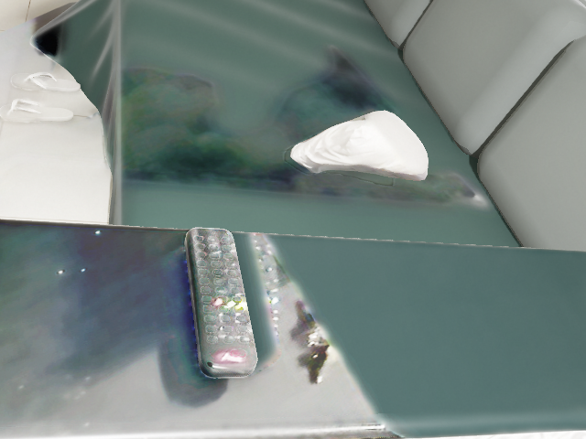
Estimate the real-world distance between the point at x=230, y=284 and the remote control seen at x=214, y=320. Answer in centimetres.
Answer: Approximately 4.4 cm
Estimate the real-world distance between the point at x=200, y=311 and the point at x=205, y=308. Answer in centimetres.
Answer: Approximately 0.4 cm
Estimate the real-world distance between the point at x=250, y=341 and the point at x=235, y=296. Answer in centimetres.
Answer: Approximately 4.7 cm
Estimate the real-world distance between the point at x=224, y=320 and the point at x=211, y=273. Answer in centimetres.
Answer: Approximately 5.5 cm
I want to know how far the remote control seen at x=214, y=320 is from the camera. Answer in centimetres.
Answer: Approximately 52.9 cm
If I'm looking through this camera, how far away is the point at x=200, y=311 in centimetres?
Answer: Approximately 53.3 cm
